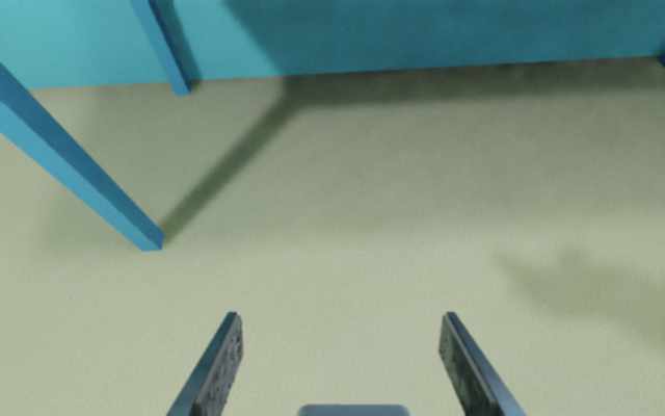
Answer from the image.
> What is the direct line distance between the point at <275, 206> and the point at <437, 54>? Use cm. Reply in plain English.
As the crow flies, the point at <275, 206> to the point at <437, 54> is 74.0 cm.
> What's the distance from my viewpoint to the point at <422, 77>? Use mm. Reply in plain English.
Looking through the camera, the point at <422, 77> is about 1147 mm away.
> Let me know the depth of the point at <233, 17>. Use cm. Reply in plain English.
The distance between the lens and the point at <233, 17> is 97.1 cm.
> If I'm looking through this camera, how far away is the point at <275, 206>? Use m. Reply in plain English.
The point at <275, 206> is at a depth of 0.894 m.
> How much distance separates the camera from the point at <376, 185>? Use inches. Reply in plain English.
The point at <376, 185> has a depth from the camera of 36.5 in.
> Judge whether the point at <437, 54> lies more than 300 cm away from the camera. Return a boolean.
False
